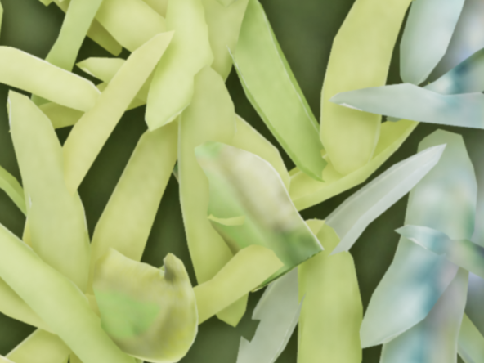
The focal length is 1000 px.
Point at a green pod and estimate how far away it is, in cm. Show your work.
Pixel: (267, 221)
Opposite edges: (209, 140), (288, 271)
Size in pixels = √((288 − 209)² + (271 − 140)²) = 153 px
Physical size ≈ 2.8 cm
Distance = focal length × physical size ÷ size in pixels = 1000 × 2.8 ÷ 153 = 18.3 cm
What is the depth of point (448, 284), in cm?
17.1
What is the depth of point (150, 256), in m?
0.192
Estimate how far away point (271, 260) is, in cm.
17.3
